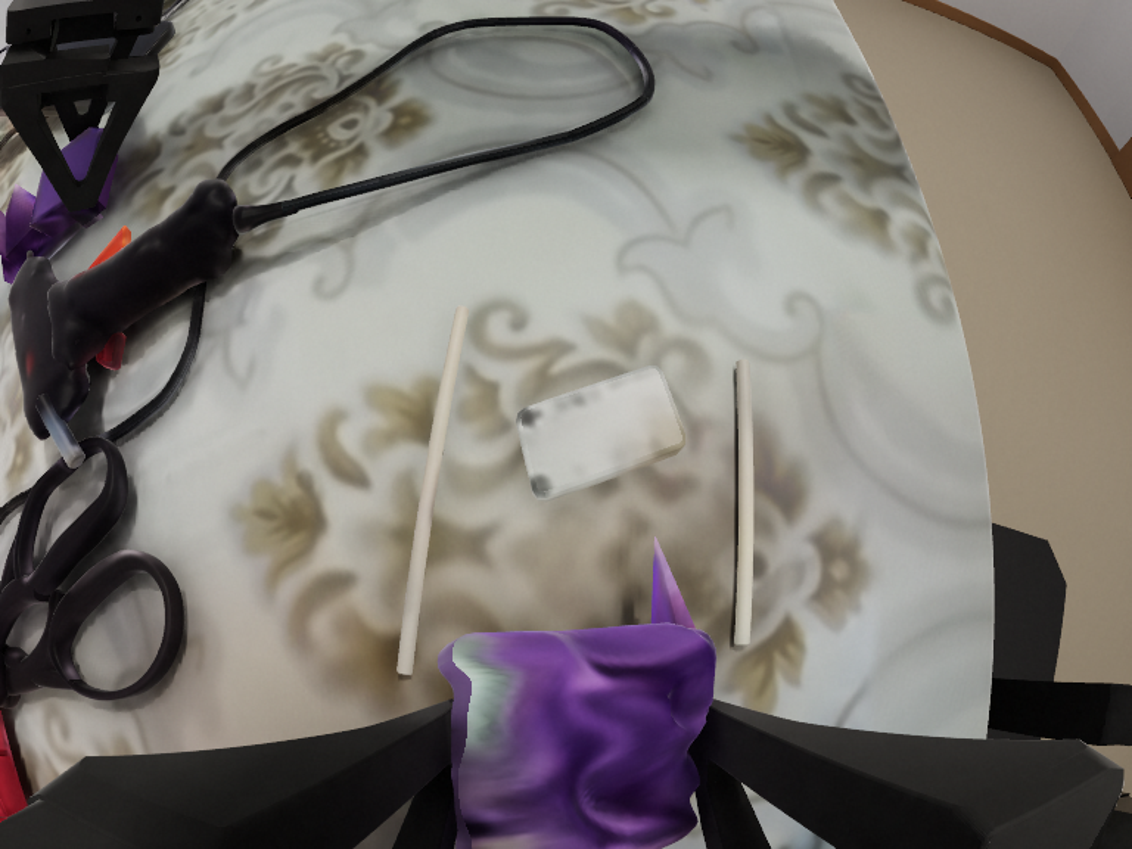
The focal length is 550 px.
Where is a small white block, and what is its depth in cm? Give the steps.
Pixel: (649, 429)
Edges: (524, 458), (674, 405)
Apparent size = √((674 - 524)² + (458 - 405)²) = 159 px
Real size ≈ 4.1 cm
Depth = focal length · real size / apparent size = 550 · 4.1 / 159 = 14.2 cm
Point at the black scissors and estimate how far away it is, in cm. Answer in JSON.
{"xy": [21, 591], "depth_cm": 11.2}
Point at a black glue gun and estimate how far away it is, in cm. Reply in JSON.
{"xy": [174, 249], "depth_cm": 14.4}
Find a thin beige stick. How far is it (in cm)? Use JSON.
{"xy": [422, 541], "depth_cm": 13.4}
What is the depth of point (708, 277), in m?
0.164
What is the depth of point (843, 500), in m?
0.140
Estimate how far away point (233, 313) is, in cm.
16.2
